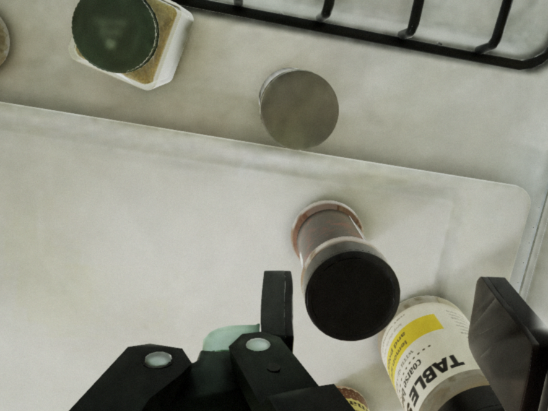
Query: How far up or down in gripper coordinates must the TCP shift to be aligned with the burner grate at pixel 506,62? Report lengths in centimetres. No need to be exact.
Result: It's 4cm up in the gripper's frame.
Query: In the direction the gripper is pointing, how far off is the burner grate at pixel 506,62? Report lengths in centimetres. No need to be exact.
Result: Around 30cm forward.
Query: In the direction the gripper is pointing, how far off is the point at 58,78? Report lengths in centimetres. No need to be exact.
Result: Around 29cm forward.
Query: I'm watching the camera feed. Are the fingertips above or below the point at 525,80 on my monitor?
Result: The fingertips appear below the point at 525,80 in the image.
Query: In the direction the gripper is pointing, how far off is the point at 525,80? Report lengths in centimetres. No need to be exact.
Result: Around 30cm forward.
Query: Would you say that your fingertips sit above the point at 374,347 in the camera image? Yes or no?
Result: Yes.
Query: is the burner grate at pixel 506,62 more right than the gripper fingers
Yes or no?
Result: Yes
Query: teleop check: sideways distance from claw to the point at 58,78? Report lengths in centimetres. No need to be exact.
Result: 17cm to the left.
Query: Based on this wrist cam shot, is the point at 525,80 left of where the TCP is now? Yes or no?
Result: No
